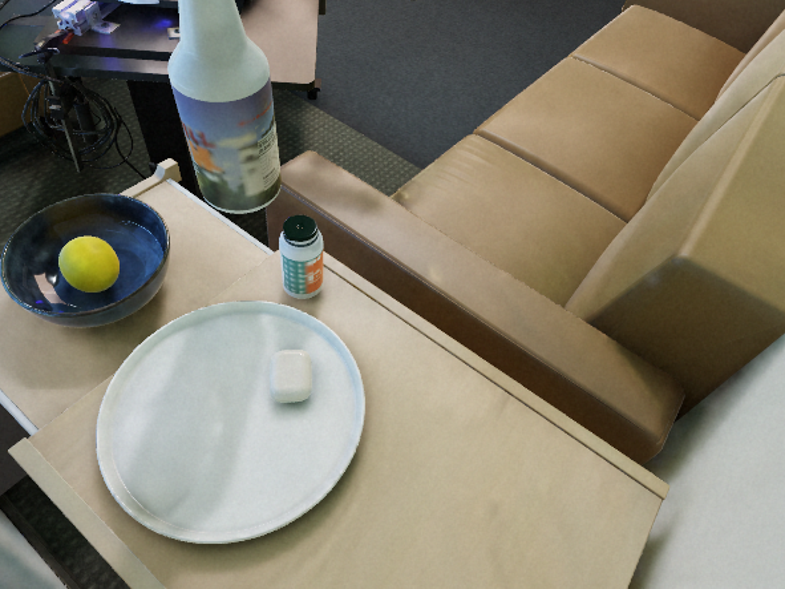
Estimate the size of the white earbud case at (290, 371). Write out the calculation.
Actual size ≈ 5.8 cm
Edge pixels: (290, 349), (290, 402)
Size in the image = 402 - 349 = 53 px
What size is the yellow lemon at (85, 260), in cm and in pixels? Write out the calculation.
Actual size ≈ 7.1 cm
Edge pixels: (67, 242), (110, 285)
Size in the image = √((110 - 67)² + (285 - 242)²) = 61 px
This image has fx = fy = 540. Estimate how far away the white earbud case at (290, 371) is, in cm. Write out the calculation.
Depth = focal length × actual size / size in the image = 540 × 5.8 / 53 = 59.1 cm
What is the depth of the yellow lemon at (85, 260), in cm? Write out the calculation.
Depth = focal length × actual size / size in the image = 540 × 7.1 / 61 = 62.9 cm
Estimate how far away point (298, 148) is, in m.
2.010
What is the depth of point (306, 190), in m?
0.853
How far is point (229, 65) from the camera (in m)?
0.453
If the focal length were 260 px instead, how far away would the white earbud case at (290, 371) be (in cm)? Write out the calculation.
Depth = focal length × actual size / size in the image = 260 × 5.8 / 53 = 28.5 cm
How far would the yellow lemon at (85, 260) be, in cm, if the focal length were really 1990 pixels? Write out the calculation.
Depth = focal length × actual size / size in the image = 1990 × 7.1 / 61 = 231.6 cm
